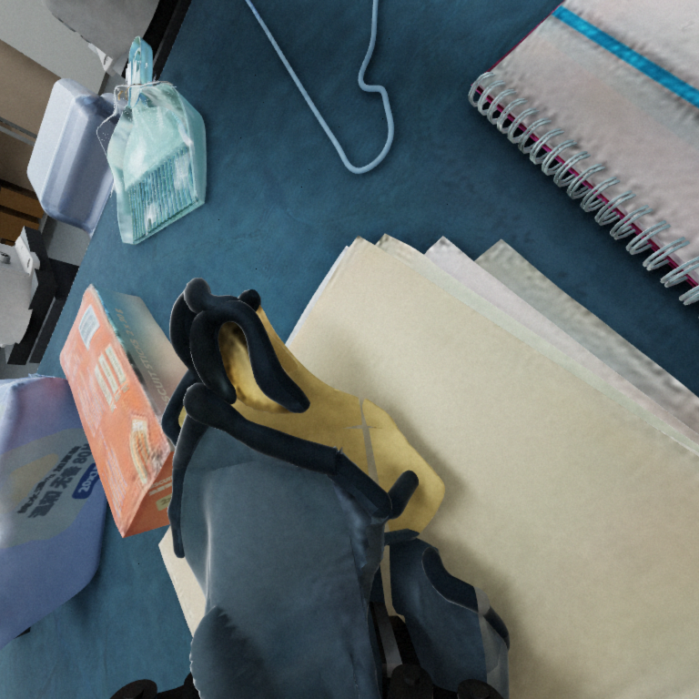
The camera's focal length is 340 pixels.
Operator: Under 20 cm from my fingertips to the light blue hanger? Yes or no?
Robot: no
Operator: Give the up/down error between the gripper's forward axis and the green dustpan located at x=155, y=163, measured in the wrist camera view.
Robot: Estimate: 33.0 cm up.
Operator: Compute the distance along the gripper's forward axis from the finger tips to the light purple wipes pack.
Robot: 16.2 cm ahead.
Operator: For the light purple wipes pack, what's the left/right correction for the gripper?
Robot: Close to 26.6 cm left.
Operator: Give the depth of the green dustpan relative to the camera.
Robot: That's 33.8 cm.
Operator: Side offset from my fingertips to the green dustpan?
Robot: From here, 16.9 cm left.
